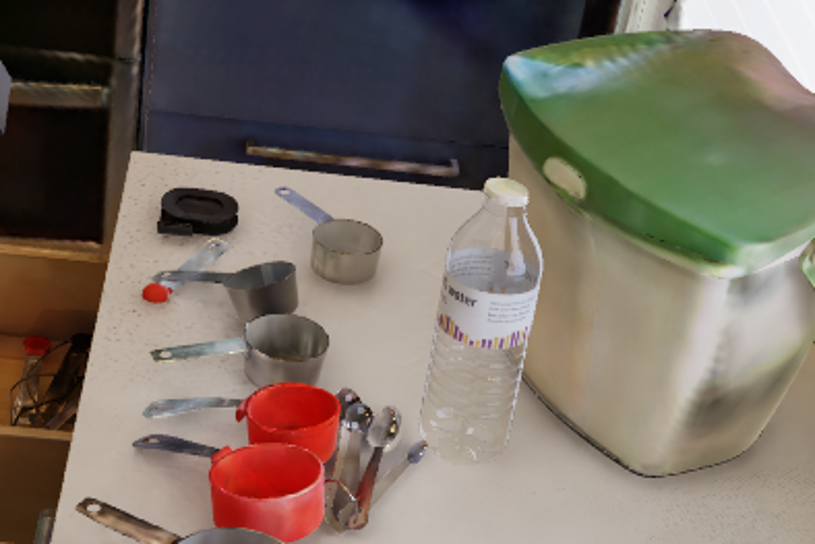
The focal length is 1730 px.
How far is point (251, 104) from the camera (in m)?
2.682
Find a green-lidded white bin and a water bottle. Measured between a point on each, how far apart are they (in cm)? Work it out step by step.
Green-lidded white bin: pixel (720, 307), depth ≈ 109.1 cm
Water bottle: pixel (476, 414), depth ≈ 116.0 cm
Difference in the image plane ≈ 16.4 cm
Depth difference = 116.0 - 109.1 = 6.9 cm
Straight-line distance = √(difference in the image plane² + depth difference²) = √(16.4² + 6.9²) = 17.8 cm
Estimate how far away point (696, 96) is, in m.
1.172
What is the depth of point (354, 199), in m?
1.478
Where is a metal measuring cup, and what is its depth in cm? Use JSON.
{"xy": [272, 363], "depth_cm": 120.5}
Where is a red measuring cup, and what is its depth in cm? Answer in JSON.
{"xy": [290, 402], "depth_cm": 118.4}
